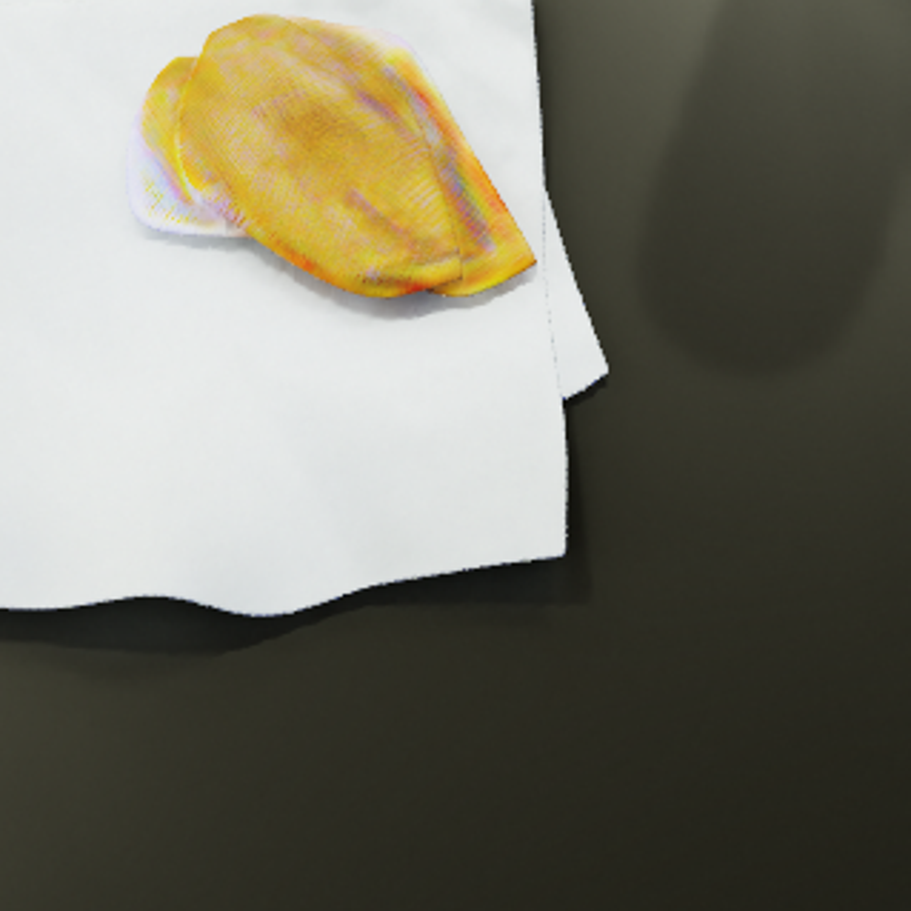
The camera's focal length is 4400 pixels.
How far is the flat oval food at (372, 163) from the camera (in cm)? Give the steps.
True size ≈ 9.6 cm
Endpoints: (148, 90), (508, 208)
Size in pixels = √((508 − 148)² + (208 − 90)²) = 379 px
Depth = focal length × true size ÷ size in pixels = 4400 × 9.6 ÷ 379 = 111.5 cm
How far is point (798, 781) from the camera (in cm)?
105.8
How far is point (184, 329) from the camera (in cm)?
110.5
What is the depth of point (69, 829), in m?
1.06
